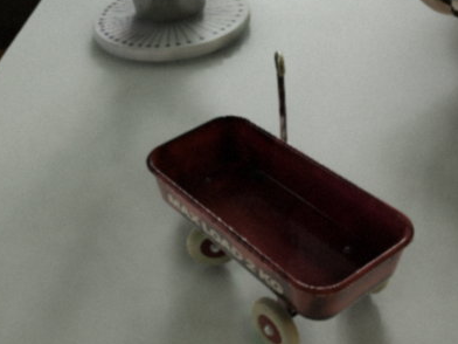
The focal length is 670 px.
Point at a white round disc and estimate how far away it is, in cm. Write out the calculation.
Pixel: (209, 35)
Edge pixels: (93, 30), (249, 18)
Span in the image = √((249 - 93)² + (30 - 18)²) = 156 px
True span ≈ 10.0 cm
Distance = focal length · true span / span in the image = 670 · 10.0 / 156 = 42.9 cm
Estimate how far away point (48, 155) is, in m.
0.347
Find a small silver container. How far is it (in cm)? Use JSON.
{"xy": [153, 4], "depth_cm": 42.0}
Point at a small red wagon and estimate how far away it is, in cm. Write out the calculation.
Pixel: (327, 225)
Edge pixels: (207, 265), (331, 169)
Span in the image = √((331 - 207)² + (265 - 169)²) = 157 px
True span ≈ 6.3 cm
Distance = focal length · true span / span in the image = 670 · 6.3 / 157 = 26.9 cm
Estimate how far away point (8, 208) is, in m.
0.316
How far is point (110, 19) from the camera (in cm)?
44.4
